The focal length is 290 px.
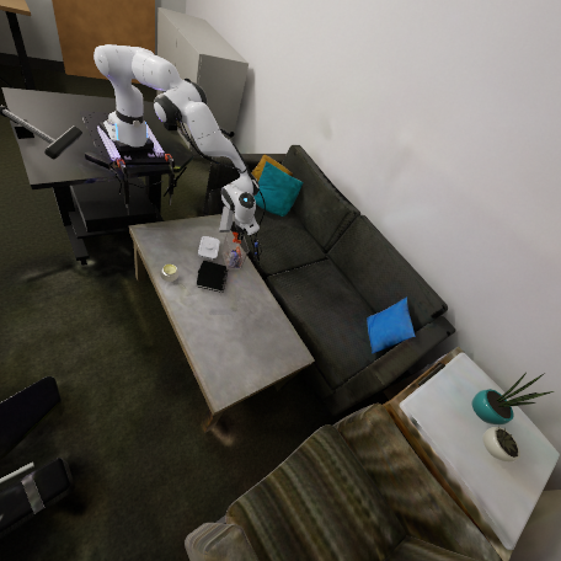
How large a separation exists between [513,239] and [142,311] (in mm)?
2070

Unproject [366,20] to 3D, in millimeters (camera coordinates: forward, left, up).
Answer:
(1751, -503, 1527)

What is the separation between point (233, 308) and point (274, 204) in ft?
2.933

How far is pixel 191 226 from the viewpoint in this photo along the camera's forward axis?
178.0 cm

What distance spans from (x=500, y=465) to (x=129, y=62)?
223.1cm

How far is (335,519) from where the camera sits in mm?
1059

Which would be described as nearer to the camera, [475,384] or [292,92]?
[475,384]

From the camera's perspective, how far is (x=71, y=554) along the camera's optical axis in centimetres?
112.0

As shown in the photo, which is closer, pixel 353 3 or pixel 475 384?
pixel 475 384

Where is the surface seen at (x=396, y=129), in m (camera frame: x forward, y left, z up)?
(1.757, -0.692, 0.895)

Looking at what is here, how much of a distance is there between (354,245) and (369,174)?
496 millimetres

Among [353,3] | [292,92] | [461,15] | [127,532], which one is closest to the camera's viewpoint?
[127,532]

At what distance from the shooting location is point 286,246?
2021 millimetres

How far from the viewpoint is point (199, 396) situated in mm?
1623

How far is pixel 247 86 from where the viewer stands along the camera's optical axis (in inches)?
109.30

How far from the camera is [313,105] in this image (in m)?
2.215

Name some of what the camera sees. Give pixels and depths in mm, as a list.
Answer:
- black spiral notebook (214, 272): 1597 mm
- white lid (206, 252): 1647 mm

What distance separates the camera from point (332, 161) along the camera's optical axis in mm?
2194
